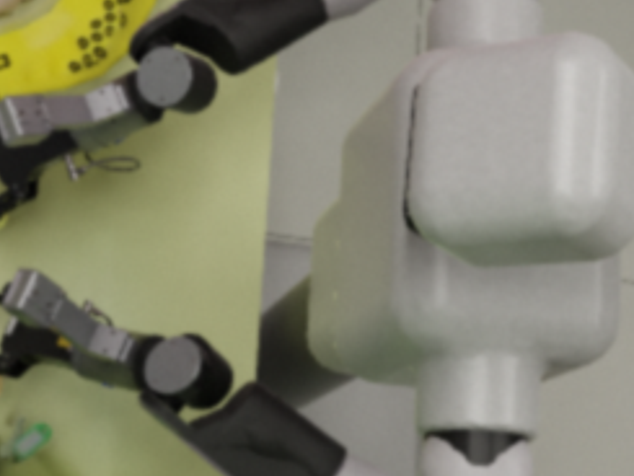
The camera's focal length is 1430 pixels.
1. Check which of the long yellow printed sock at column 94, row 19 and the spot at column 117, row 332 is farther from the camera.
the long yellow printed sock at column 94, row 19
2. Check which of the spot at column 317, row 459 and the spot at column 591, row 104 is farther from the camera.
the spot at column 317, row 459
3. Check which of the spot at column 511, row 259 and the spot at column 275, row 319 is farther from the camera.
the spot at column 275, row 319
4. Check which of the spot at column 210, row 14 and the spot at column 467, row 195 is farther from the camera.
the spot at column 210, row 14
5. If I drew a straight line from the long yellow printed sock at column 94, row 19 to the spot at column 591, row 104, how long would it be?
roughly 0.84 metres
